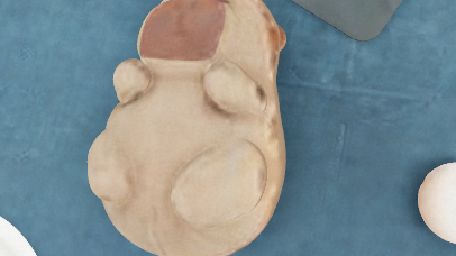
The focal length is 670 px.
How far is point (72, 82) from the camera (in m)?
0.616
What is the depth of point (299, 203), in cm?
55.7
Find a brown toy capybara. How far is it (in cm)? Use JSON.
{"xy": [218, 163], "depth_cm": 43.4}
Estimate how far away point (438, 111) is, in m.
0.562
